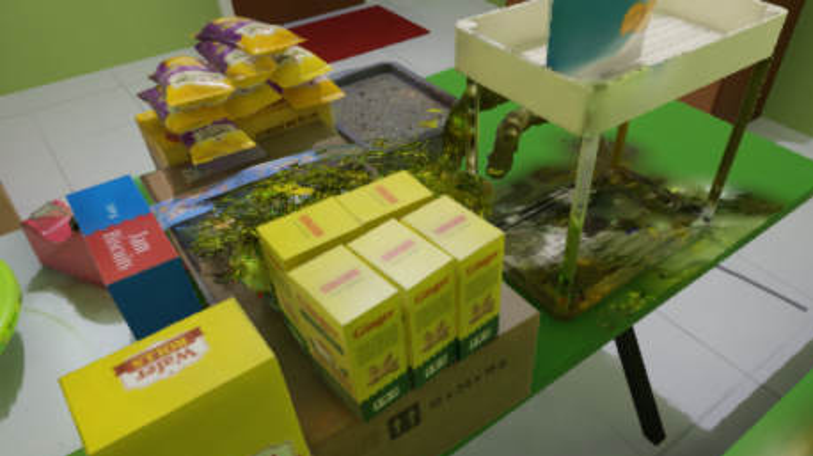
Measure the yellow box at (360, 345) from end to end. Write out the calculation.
Actual span ≈ 13.1 cm
Endpoints: (332, 248), (380, 413)
Span in pixels = √((380 - 332)² + (413 - 248)²) = 172 px
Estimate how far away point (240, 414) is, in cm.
35.2
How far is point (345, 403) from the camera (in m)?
0.453
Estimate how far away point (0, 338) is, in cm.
55.6
